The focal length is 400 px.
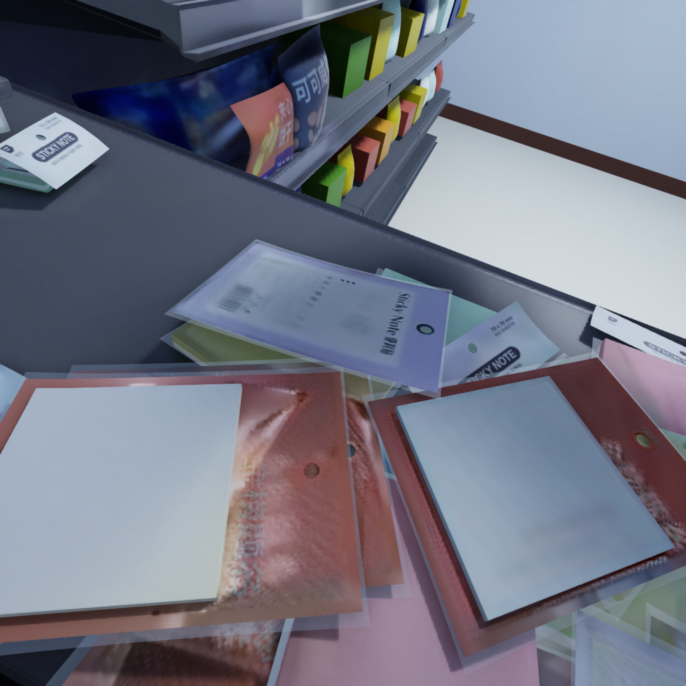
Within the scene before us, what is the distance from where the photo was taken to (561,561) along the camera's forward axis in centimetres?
13.3

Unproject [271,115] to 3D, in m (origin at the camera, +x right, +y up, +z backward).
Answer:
(-0.108, 0.346, -0.604)

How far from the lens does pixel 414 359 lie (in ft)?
0.61

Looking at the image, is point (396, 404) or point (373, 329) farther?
point (373, 329)

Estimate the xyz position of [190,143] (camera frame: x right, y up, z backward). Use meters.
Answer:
(-0.227, 0.297, -0.592)

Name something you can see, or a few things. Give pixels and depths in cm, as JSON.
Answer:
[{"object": "dark blue snack bag", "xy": [307, 56], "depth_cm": 69.5}, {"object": "purple note pack", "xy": [277, 284], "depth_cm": 21.9}, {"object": "orange-red white note packs", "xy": [158, 454], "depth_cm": 14.1}, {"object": "small green-white note pack", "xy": [61, 161], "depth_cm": 26.3}, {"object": "red white note pack", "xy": [559, 455], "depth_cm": 15.9}]

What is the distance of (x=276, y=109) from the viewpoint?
24.44 inches

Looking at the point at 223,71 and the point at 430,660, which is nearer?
the point at 430,660

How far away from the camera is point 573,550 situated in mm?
136

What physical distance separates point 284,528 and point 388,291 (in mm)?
144

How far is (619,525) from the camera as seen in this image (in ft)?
0.47

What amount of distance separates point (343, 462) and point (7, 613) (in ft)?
0.34

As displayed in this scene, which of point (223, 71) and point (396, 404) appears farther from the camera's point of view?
point (223, 71)

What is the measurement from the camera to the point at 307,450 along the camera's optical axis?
0.489 feet

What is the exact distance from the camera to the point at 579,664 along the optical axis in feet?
0.40

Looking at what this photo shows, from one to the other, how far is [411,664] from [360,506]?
0.150 feet

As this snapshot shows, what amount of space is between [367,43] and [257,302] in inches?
42.49

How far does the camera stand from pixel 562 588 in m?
0.13
